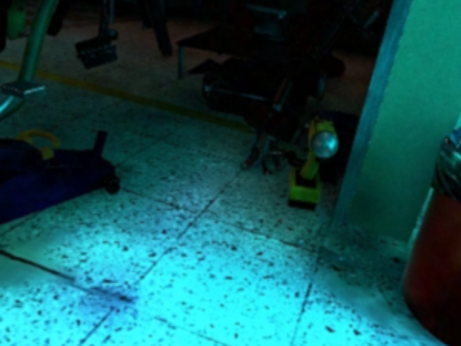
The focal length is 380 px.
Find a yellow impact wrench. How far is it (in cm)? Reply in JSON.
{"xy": [326, 143], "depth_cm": 87.7}
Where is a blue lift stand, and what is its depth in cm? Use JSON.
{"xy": [5, 168], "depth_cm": 75.0}
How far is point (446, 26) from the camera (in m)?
0.74
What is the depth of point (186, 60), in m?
2.21
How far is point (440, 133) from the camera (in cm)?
82.5
